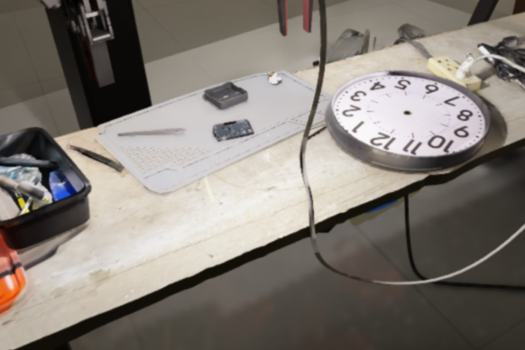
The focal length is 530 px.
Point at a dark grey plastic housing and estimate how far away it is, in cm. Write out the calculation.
Pixel: (225, 96)
Edge pixels: (209, 101), (243, 89)
Size in pixels = sqrt((243 - 209)^2 + (101 - 89)^2) = 36 px
Real size: about 6.2 cm
Depth = focal length * real size / size in pixels = 530 * 6.2 / 36 = 91.3 cm
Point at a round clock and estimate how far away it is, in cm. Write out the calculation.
Pixel: (394, 132)
Edge pixels: (326, 107), (487, 134)
Size in pixels = sqrt((487 - 326)^2 + (134 - 107)^2) = 163 px
Real size: about 24.8 cm
Depth = focal length * real size / size in pixels = 530 * 24.8 / 163 = 80.6 cm
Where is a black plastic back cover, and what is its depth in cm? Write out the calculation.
Pixel: (244, 129)
Edge pixels: (213, 133), (251, 126)
Size in pixels = sqrt((251 - 213)^2 + (133 - 126)^2) = 39 px
Real size: about 6.1 cm
Depth = focal length * real size / size in pixels = 530 * 6.1 / 39 = 82.9 cm
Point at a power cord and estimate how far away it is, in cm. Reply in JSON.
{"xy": [324, 22], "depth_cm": 50.7}
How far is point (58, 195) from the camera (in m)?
0.646
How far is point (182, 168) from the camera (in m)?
0.742
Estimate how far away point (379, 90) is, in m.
0.891
